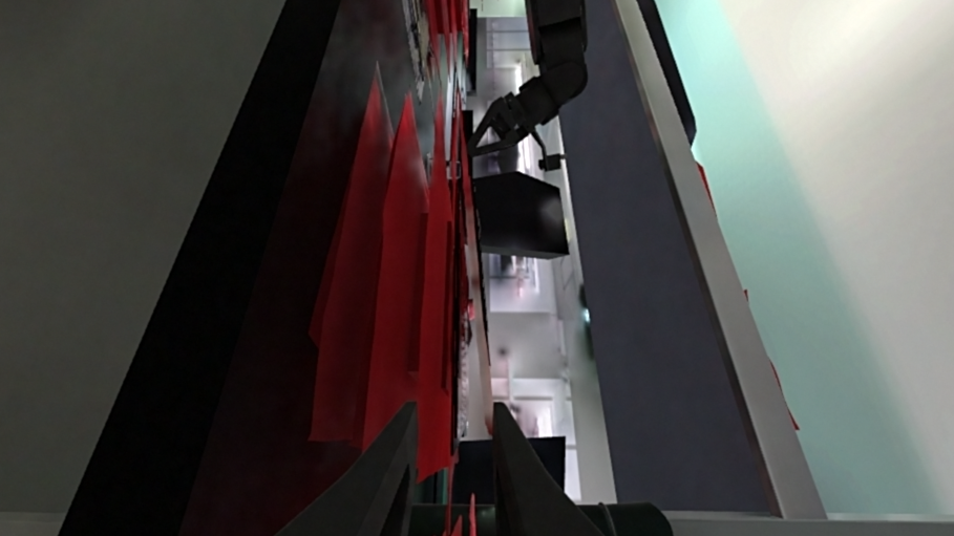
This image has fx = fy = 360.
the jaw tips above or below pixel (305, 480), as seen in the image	above
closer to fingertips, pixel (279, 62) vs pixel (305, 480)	pixel (305, 480)
